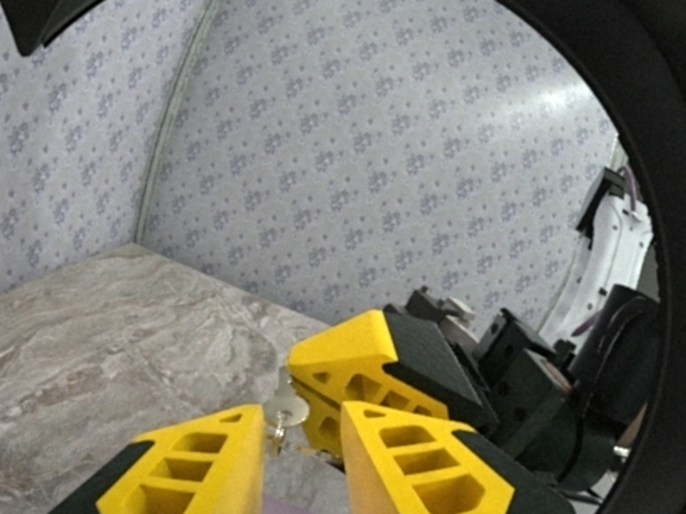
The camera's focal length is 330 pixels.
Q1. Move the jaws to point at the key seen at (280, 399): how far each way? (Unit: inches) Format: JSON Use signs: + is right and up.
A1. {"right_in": -0.3, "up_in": 0.0}

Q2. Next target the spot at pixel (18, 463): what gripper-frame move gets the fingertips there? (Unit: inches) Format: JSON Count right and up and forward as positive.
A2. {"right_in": -10.3, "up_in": -5.8, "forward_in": 1.8}

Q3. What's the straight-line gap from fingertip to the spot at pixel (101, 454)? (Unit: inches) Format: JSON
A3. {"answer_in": 10.9}

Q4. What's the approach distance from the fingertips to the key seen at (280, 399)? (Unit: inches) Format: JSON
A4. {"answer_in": 0.3}

